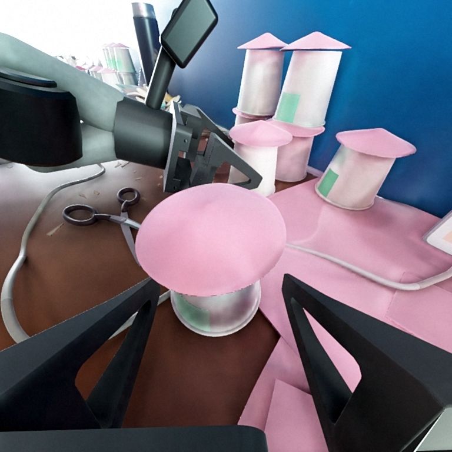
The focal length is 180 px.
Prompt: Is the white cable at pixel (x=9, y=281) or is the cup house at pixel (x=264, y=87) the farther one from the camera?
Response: cup house

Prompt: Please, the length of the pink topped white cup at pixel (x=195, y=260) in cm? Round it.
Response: 10

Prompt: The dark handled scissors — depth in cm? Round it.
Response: 19

